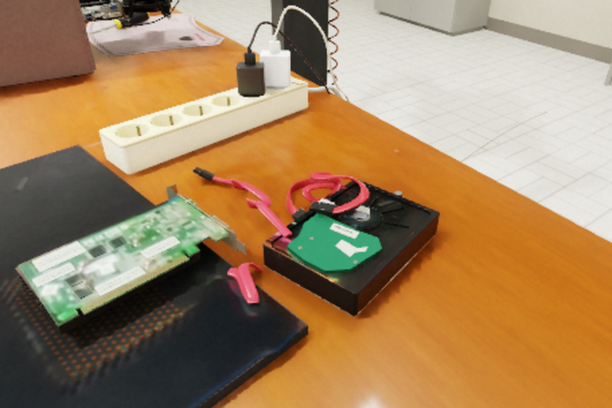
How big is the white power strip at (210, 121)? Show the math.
Physical span: about 29.2 cm
Edge pixels: (105, 154), (307, 92)
Span in pixels = sqrt((307 - 105)^2 + (154 - 92)^2) = 211 px
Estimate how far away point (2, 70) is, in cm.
73.8
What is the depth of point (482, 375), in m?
0.350
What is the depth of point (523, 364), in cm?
35.9
